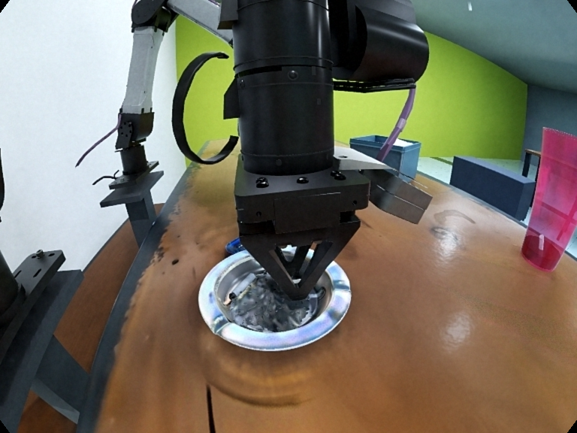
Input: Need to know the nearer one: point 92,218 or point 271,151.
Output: point 271,151
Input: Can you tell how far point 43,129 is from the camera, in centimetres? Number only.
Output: 52.6
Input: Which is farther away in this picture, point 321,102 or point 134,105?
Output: point 134,105
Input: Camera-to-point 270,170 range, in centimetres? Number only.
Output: 12.5
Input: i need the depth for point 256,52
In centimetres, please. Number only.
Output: 9.9
